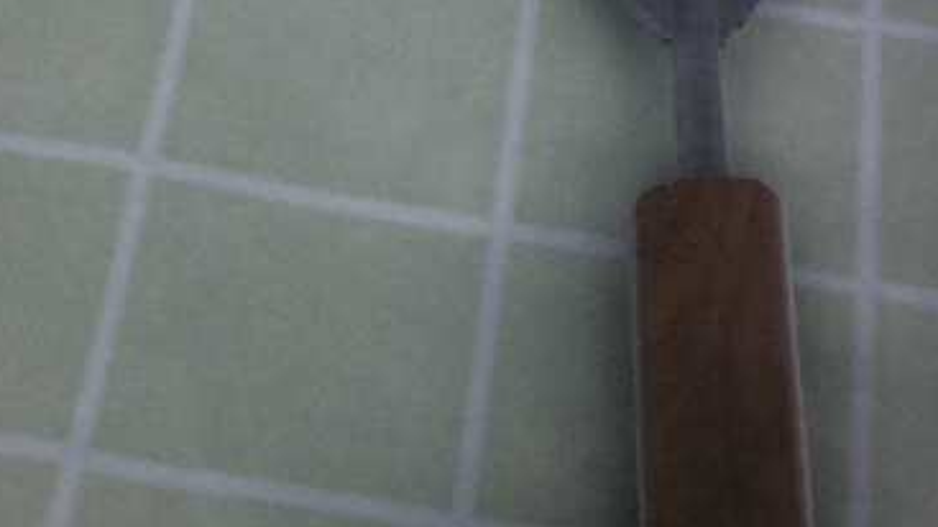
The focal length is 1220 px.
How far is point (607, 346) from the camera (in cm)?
15.2
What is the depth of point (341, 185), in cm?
15.8
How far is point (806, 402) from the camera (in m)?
0.150
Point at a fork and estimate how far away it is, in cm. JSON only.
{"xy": [696, 392], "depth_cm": 13.3}
